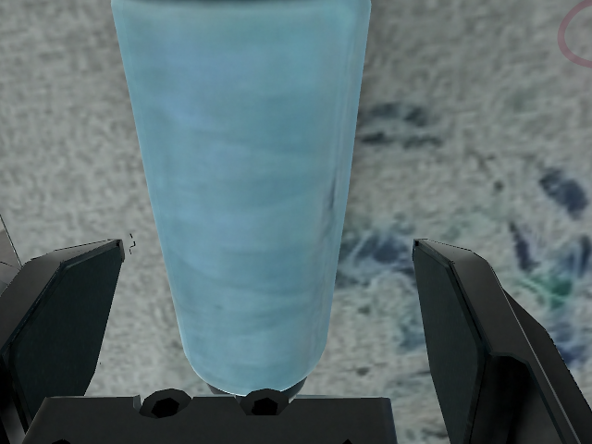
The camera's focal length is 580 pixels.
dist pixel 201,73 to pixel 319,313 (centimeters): 6
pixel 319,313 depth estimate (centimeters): 14
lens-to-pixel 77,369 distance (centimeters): 11
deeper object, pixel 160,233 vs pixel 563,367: pixel 160,233
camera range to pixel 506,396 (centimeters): 9
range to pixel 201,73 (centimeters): 10
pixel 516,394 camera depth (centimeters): 9
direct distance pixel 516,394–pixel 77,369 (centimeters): 8
